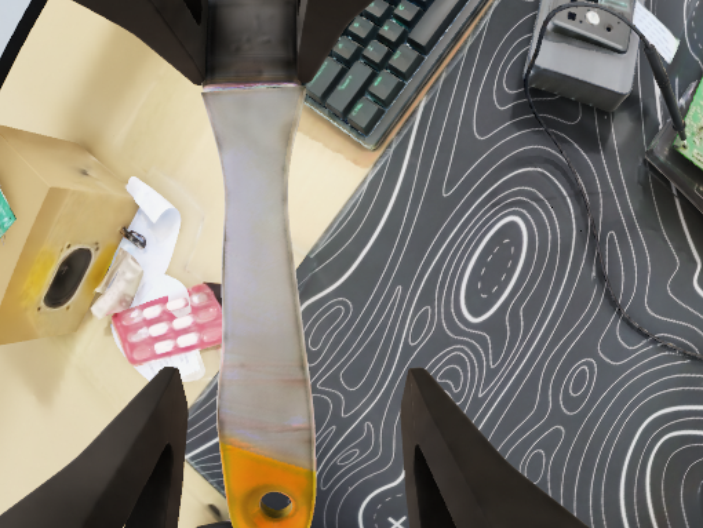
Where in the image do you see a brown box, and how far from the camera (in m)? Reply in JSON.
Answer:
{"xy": [47, 199], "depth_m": 0.303}

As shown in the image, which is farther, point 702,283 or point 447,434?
point 702,283

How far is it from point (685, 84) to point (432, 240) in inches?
8.93

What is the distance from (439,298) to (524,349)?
71mm

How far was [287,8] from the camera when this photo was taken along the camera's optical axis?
0.345ft

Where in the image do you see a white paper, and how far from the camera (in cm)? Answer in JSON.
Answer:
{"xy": [157, 235], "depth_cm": 40.4}

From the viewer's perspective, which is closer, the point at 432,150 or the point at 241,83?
the point at 241,83

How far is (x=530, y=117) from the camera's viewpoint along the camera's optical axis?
1.080 feet

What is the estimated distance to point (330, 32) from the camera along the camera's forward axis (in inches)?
3.20

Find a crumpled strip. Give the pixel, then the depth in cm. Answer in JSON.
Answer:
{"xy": [115, 302], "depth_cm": 39.5}

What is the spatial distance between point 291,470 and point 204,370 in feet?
1.009

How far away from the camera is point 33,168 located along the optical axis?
30.4cm

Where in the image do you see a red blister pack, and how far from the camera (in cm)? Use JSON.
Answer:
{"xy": [144, 334], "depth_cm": 40.3}

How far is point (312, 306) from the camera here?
1.219 ft

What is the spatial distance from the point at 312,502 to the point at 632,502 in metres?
0.328

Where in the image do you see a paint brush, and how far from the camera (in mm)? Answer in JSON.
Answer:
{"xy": [254, 327], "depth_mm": 108}

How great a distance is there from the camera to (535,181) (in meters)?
0.330

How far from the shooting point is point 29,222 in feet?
0.998

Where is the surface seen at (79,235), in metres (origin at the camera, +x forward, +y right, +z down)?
(0.357, -0.214, -0.021)

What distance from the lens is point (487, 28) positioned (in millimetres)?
333

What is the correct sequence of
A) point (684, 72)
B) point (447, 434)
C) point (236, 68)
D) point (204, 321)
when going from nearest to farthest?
1. point (447, 434)
2. point (236, 68)
3. point (684, 72)
4. point (204, 321)

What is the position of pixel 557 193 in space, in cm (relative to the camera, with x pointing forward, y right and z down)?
(32.7, 14.3, -4.7)
